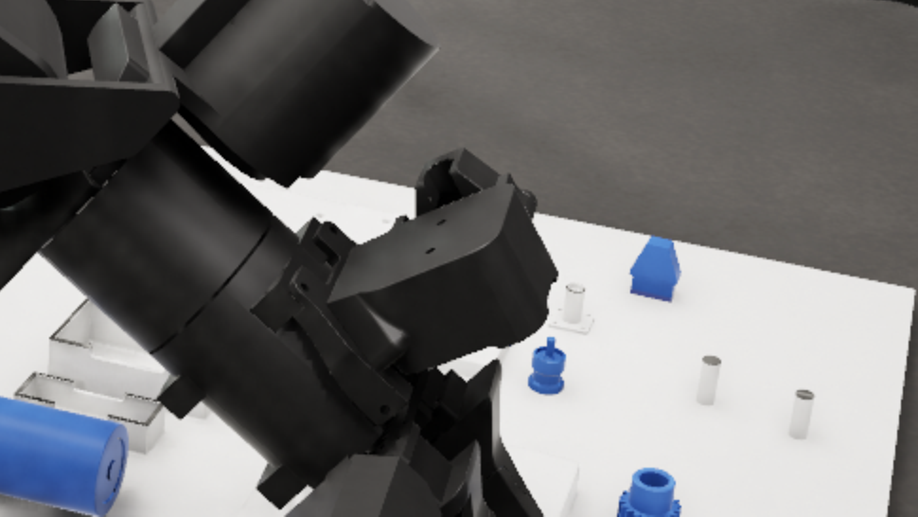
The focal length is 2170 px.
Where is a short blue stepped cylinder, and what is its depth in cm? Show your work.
Location: (546, 368)
Edge pixels: (544, 395), (549, 337)
Size in pixels = √((549 − 544)² + (395 − 337)²) = 58 px
Physical size ≈ 2.4 cm
Distance = focal length × physical size / size in pixels = 2170 × 2.4 / 58 = 89.8 cm
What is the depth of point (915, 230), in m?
1.070
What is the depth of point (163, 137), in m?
0.642
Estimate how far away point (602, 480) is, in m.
0.817
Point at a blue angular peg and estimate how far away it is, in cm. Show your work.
Location: (663, 264)
Edge pixels: (649, 297), (663, 238)
Size in pixels = √((663 − 649)² + (297 − 238)²) = 61 px
Physical size ≈ 2.8 cm
Distance = focal length × physical size / size in pixels = 2170 × 2.8 / 61 = 99.6 cm
